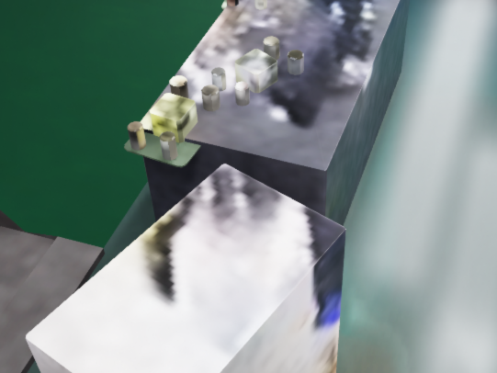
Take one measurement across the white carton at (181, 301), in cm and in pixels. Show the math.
Real size ≈ 12.7 cm
Edges: (64, 301), (340, 301)
Apparent size = 340 - 64 = 276 px
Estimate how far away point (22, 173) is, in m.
1.543
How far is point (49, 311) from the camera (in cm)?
46.3
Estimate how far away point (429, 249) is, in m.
0.521
